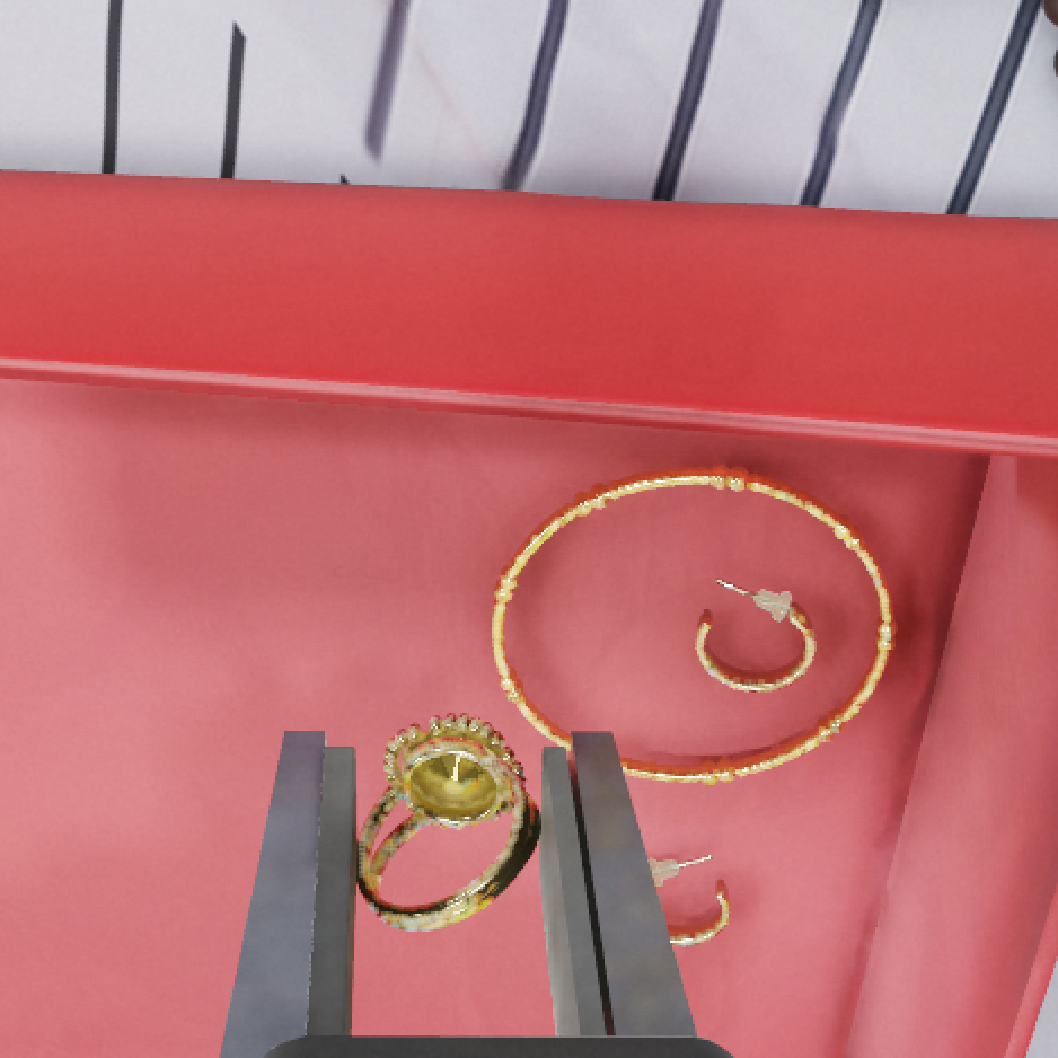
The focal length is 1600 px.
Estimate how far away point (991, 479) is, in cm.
22.8
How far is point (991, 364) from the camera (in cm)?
17.9
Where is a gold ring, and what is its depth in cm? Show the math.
Pixel: (459, 759)
Opposite edges: (419, 931), (483, 724)
Size in pixels = sqrt((483 - 419)**2 + (931 - 724)**2) = 217 px
Real size ~ 2.2 cm
Depth = focal length * real size / size in pixels = 1600 * 2.2 / 217 = 16.2 cm
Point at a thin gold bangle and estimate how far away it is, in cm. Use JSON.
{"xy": [657, 477], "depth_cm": 23.1}
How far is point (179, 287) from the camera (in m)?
0.192
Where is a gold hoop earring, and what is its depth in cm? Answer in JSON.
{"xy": [792, 671], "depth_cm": 24.8}
